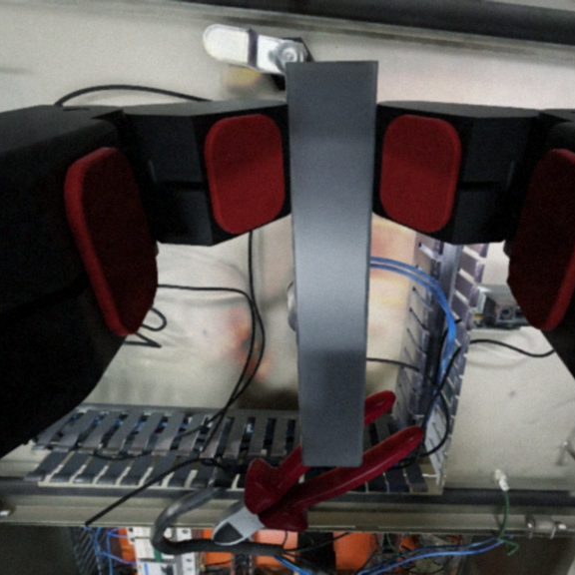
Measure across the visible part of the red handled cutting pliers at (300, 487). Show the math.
True size ≈ 13.5 cm
Edge pixels: (218, 515), (414, 449)
Apparent size = √((414 - 218)² + (515 - 449)²) = 207 px
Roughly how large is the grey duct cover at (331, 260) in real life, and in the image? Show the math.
True size ≈ 17.7 cm
Edge pixels: (331, 61), (331, 466)
Apparent size = 466 - 61 = 405 px
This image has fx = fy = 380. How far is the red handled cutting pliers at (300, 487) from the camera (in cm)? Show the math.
Depth = focal length × true size / apparent size = 380 × 13.5 / 207 = 24.8 cm
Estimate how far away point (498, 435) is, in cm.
31.0
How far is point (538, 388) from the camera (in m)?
0.298
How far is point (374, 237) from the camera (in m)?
0.255
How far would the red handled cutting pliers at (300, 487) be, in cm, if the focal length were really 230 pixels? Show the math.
Depth = focal length × true size / apparent size = 230 × 13.5 / 207 = 15.0 cm
